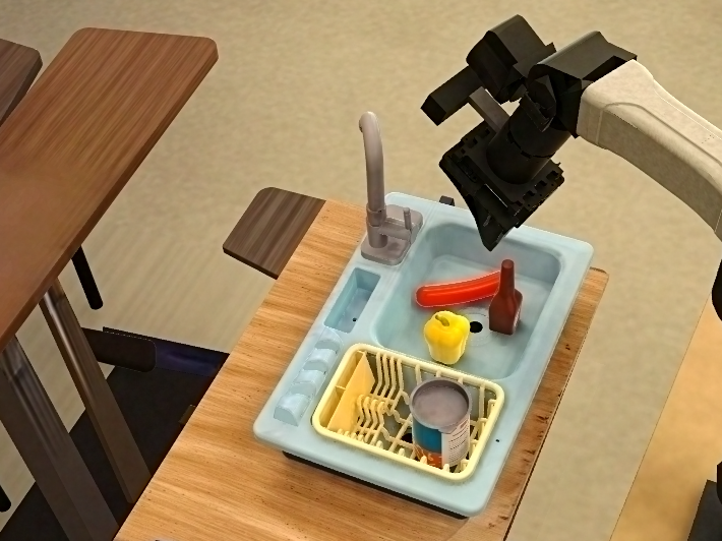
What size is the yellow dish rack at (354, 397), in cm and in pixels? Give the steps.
True span: about 18.6 cm
Edge pixels: (329, 382), (488, 438)
Apparent span = sqrt((488 - 329)^2 + (438 - 382)^2) = 169 px
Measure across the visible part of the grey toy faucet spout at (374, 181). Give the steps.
True span: about 13.0 cm
Edge pixels: (368, 112), (378, 224)
Apparent span = sqrt((378 - 368)^2 + (224 - 112)^2) = 112 px
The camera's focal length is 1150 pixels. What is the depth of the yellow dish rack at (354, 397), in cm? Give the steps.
Distance = focal length * true span / apparent span = 1150 * 18.6 / 169 = 126.6 cm
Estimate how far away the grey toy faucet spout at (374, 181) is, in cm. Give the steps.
Distance = focal length * true span / apparent span = 1150 * 13.0 / 112 = 133.5 cm
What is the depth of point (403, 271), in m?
1.37
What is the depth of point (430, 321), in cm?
131.5
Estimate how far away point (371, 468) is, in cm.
120.8
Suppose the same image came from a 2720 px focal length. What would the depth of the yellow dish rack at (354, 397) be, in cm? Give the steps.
Distance = focal length * true span / apparent span = 2720 * 18.6 / 169 = 299.4 cm
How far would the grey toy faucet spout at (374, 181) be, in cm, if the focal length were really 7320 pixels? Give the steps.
Distance = focal length * true span / apparent span = 7320 * 13.0 / 112 = 849.6 cm
